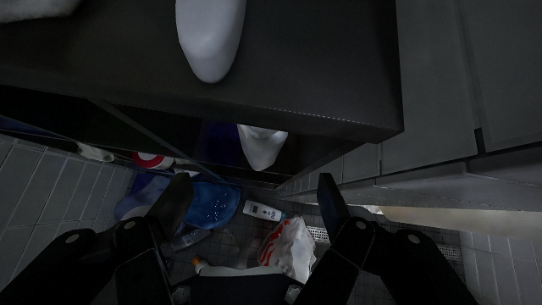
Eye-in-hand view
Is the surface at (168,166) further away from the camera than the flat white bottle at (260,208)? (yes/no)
No
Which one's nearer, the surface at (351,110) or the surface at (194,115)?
The surface at (351,110)
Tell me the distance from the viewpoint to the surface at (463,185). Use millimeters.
About 114 mm
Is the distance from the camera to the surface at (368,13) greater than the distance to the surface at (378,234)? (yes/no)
Yes
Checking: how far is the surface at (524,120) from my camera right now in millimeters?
About 74 mm
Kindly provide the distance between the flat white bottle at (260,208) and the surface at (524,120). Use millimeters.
About 933 mm
